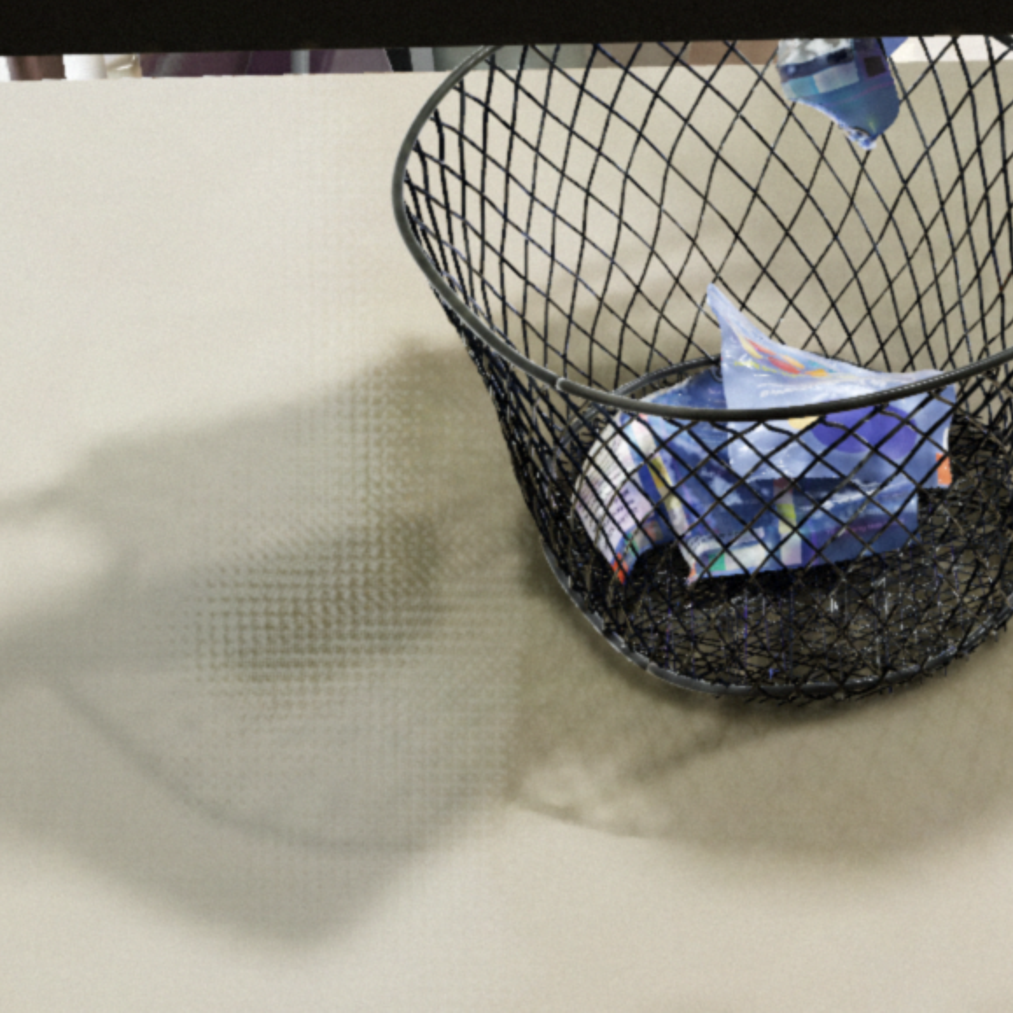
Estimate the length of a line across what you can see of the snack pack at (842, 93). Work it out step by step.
True size ~ 2.9 cm
Edge pixels: (784, 93), (897, 93)
Apparent size = 897 - 784 = 113 px
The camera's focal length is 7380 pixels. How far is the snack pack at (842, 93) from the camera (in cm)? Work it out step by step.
Distance = focal length * true size / apparent size = 7380 * 2.9 / 113 = 189.4 cm
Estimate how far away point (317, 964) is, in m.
1.800
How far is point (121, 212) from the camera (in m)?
2.075
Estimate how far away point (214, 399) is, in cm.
199.6
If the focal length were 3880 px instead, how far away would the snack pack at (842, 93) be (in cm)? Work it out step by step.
Distance = focal length * true size / apparent size = 3880 * 2.9 / 113 = 99.6 cm
